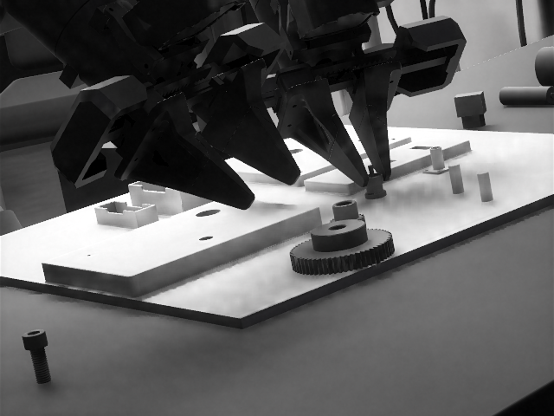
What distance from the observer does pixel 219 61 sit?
1.234 m

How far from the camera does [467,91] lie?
1.695 meters

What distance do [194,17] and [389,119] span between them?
1.714ft

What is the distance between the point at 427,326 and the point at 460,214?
208 millimetres

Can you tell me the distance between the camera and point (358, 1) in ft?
4.290

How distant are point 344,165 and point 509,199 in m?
0.130

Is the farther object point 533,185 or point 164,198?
point 164,198

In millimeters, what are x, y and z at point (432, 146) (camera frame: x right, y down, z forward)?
(112, -44, 1427)

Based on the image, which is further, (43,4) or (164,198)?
(164,198)

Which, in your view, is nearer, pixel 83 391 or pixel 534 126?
pixel 83 391

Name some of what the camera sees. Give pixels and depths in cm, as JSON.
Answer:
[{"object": "slim cylinder", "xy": [535, 95], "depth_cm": 156.8}, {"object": "large gray gear", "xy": [357, 248], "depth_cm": 117.3}, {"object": "gray block", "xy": [473, 113], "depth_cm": 153.2}, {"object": "screw", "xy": [43, 373], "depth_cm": 108.1}]

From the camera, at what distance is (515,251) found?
45.72 inches

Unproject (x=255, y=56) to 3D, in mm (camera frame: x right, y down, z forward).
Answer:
(-13, -96, 1257)

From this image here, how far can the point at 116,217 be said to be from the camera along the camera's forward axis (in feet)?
4.600

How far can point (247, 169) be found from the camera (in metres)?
1.473

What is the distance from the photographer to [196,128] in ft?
5.849

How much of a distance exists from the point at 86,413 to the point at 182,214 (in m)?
0.340

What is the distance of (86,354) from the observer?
44.17 inches
